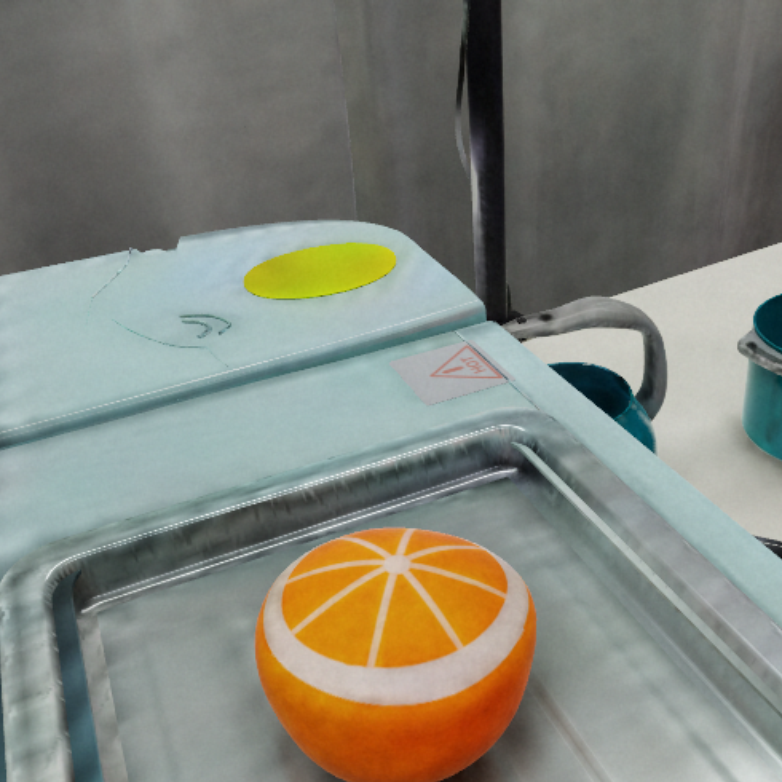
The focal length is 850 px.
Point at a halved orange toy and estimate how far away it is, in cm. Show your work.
Position in the image: (363, 685)
Edge pixels: (255, 659), (532, 659)
Apparent size = 532 - 255 = 277 px
Physical size ≈ 5.3 cm
Depth = focal length × physical size / apparent size = 850 × 5.3 / 277 = 16.3 cm
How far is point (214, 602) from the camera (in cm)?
21.5
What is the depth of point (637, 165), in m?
0.849
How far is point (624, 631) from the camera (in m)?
0.201
